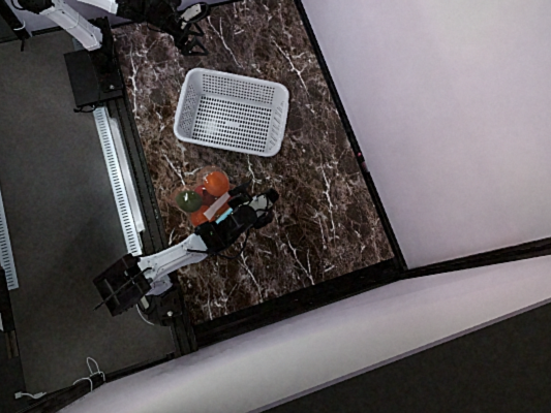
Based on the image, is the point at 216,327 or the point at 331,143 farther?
the point at 331,143

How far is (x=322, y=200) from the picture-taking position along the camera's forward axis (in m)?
1.40

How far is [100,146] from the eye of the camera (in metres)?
1.36

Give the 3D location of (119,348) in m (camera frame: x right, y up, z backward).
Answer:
(-0.470, -0.428, -1.208)

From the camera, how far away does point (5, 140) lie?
1.32 meters

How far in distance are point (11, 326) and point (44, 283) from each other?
0.488 ft

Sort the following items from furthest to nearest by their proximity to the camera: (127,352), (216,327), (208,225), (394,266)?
(394,266)
(216,327)
(127,352)
(208,225)

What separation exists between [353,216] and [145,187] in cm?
70.8

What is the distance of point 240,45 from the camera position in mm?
1515

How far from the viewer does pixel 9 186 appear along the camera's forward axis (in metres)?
1.29

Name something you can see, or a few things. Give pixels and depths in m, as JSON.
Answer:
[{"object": "grey plastic basket", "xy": [199, 80], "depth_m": 1.385}]

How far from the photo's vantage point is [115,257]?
1271 mm

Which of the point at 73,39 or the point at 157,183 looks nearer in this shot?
the point at 157,183

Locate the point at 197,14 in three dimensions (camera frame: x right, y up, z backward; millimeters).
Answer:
(-230, 568, -1197)

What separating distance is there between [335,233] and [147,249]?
62.1 centimetres

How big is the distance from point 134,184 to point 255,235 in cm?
43.9

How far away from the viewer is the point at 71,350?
1191 millimetres

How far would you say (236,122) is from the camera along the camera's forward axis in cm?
142.7
